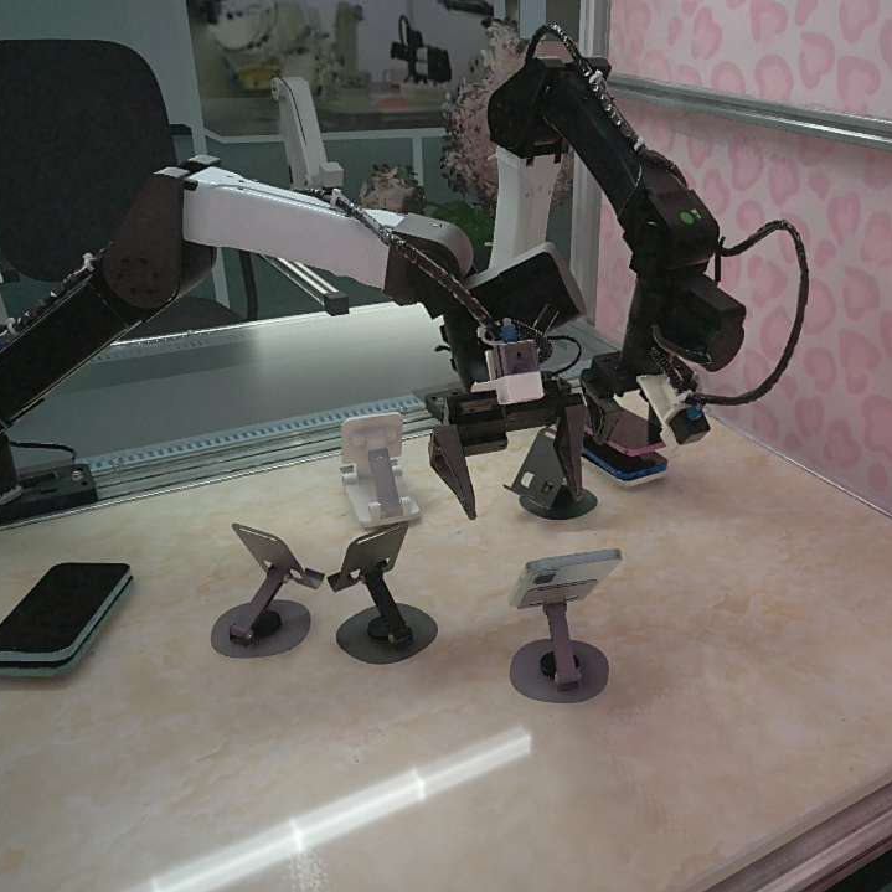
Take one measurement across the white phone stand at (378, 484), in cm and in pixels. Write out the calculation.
Physical span ≈ 11.8 cm
Edge pixels: (366, 415), (386, 524)
Span in pixels = √((386 − 366)² + (524 − 415)²) = 111 px
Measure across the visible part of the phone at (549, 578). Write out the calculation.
Physical span ≈ 7.7 cm
Edge pixels: (515, 584), (613, 568)
Span in pixels = √((613 − 515)² + (584 − 568)²) = 99 px
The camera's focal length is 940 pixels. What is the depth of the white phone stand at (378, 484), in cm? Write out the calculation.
Distance from the camera = focal length × physical span / span in pixels = 940 × 11.8 / 111 = 99.9 cm
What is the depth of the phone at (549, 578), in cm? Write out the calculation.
Distance from the camera = focal length × physical span / span in pixels = 940 × 7.7 / 99 = 73.1 cm
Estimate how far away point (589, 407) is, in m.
1.072
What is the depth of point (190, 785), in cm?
66.6
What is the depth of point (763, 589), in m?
0.913
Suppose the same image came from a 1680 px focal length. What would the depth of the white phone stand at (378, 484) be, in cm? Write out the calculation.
Distance from the camera = focal length × physical span / span in pixels = 1680 × 11.8 / 111 = 178.6 cm
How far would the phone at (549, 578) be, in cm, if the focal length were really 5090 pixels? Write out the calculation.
Distance from the camera = focal length × physical span / span in pixels = 5090 × 7.7 / 99 = 395.9 cm
